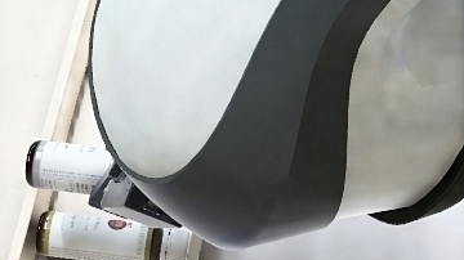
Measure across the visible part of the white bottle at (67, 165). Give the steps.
Actual size ≈ 2.3 cm
Edges: (64, 191), (70, 144)
Size in pixels = √((70 - 64)² + (191 - 144)²) = 47 px
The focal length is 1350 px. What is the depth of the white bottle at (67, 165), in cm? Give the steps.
Distance from the camera = focal length · actual size / size in pixels = 1350 · 2.3 / 47 = 66.1 cm
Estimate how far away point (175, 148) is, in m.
0.345
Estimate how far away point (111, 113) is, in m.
0.361
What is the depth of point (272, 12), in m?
0.321
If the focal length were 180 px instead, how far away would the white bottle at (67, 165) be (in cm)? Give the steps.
Distance from the camera = focal length · actual size / size in pixels = 180 · 2.3 / 47 = 8.8 cm
